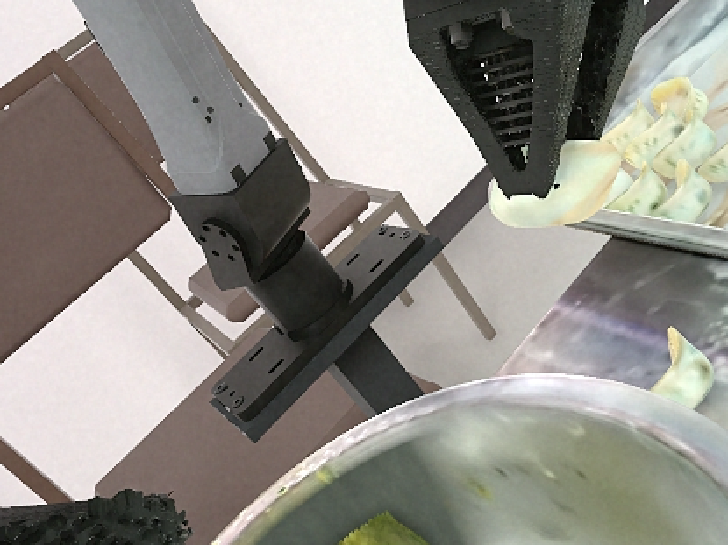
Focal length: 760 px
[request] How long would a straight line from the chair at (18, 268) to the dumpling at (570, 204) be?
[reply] 92.7cm.
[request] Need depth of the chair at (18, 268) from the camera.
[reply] 103.4cm.
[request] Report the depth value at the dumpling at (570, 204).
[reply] 26.9cm.
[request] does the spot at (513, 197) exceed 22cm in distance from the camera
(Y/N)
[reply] Y.
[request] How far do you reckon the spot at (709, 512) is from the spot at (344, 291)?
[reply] 37.6cm.
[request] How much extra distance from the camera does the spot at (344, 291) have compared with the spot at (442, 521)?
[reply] 24.5cm.
